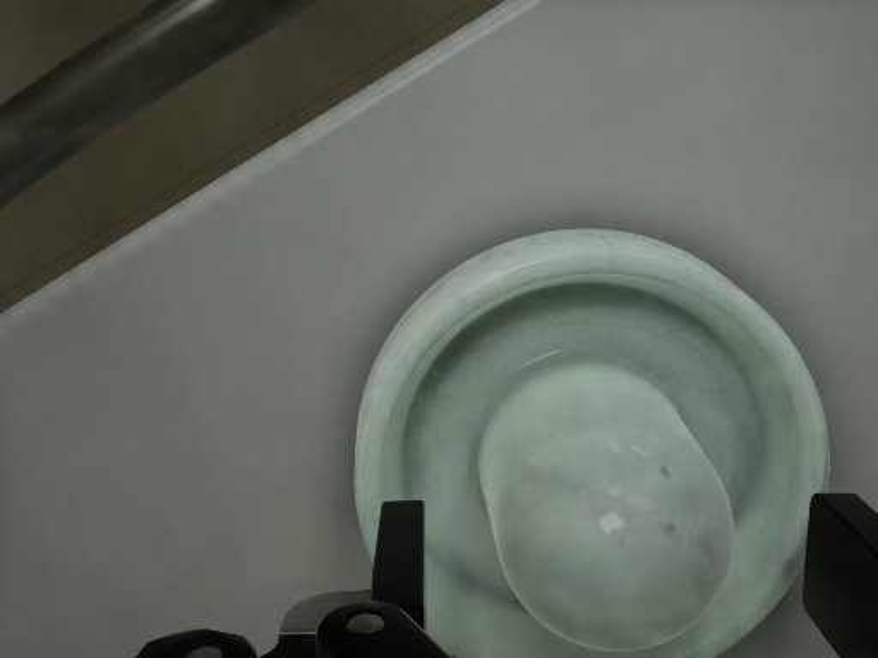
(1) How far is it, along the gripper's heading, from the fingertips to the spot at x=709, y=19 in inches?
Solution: 2.2
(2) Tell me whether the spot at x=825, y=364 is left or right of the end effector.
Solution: right
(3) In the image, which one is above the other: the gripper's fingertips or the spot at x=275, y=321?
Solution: the spot at x=275, y=321
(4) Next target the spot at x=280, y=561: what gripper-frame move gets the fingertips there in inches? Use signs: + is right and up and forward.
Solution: (-2.6, -1.3, +2.1)
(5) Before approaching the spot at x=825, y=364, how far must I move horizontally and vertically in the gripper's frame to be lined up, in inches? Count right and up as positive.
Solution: (+2.3, +0.6)
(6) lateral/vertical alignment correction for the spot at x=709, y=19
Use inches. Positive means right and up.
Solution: (+1.1, +3.5)
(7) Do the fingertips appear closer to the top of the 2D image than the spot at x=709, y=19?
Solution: no
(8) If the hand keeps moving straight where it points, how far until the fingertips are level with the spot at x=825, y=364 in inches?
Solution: 2.1
